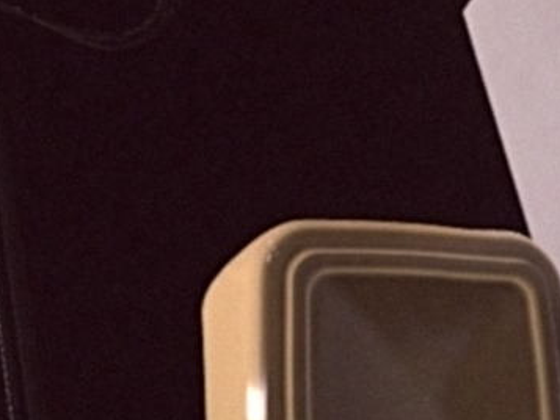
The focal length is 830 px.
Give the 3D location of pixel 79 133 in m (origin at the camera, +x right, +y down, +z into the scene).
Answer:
(-0.353, -0.134, 1.440)

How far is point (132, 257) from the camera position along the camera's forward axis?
1.40 metres

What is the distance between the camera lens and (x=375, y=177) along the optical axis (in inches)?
59.88

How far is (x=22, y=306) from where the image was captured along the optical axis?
1.19 m

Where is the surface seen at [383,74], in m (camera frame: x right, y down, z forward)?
(0.198, -0.261, 1.591)

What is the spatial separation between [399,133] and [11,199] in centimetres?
70.8

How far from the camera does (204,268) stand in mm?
1395

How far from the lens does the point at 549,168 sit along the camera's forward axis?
541 millimetres

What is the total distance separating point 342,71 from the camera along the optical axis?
1573mm

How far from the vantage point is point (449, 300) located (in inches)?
7.51

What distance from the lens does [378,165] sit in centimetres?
152.9

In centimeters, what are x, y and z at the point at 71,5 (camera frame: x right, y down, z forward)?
(-38.1, -37.5, 148.8)

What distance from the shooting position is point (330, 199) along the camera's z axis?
1489mm
